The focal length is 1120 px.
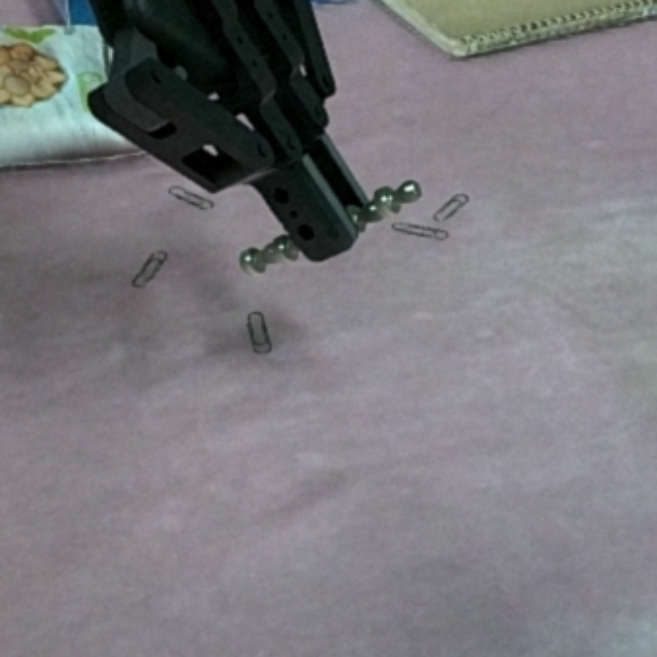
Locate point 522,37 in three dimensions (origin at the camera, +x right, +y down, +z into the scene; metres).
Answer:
(0.125, -0.188, 0.705)

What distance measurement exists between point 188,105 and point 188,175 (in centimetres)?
3.2

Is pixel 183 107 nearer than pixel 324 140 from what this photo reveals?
Yes

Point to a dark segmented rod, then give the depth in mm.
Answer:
(409, 188), 394 mm

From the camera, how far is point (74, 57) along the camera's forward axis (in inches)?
23.94

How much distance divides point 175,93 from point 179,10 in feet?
0.116

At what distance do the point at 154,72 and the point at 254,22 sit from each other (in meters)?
0.067

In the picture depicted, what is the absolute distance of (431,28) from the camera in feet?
2.320

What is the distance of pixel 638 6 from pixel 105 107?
507 millimetres

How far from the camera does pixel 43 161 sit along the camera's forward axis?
22.86 inches

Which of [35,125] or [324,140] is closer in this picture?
[324,140]

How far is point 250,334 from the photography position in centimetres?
47.6

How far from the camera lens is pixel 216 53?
36.9 cm

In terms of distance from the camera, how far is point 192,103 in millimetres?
348

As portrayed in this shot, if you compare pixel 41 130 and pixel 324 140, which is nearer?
pixel 324 140

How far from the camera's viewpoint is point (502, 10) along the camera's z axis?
0.729 metres

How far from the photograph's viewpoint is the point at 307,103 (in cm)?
40.3

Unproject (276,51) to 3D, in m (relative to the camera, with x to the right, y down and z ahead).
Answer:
(-0.019, -0.098, 0.393)
